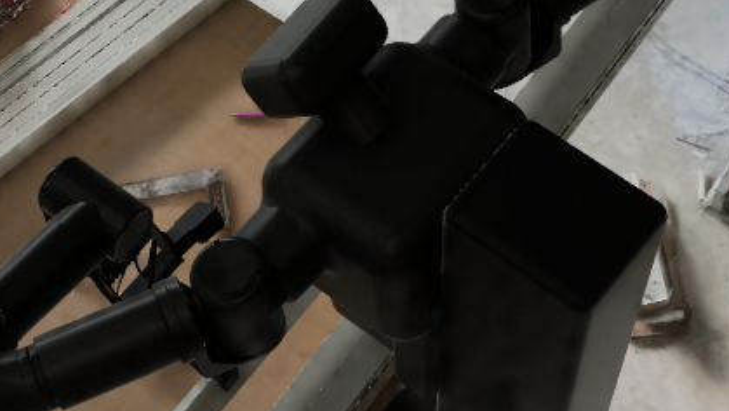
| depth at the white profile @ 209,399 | 2.01 m |
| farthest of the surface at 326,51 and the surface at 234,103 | The surface at 234,103 |
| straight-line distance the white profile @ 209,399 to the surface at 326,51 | 0.58 m |
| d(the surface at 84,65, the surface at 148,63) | 0.11 m |
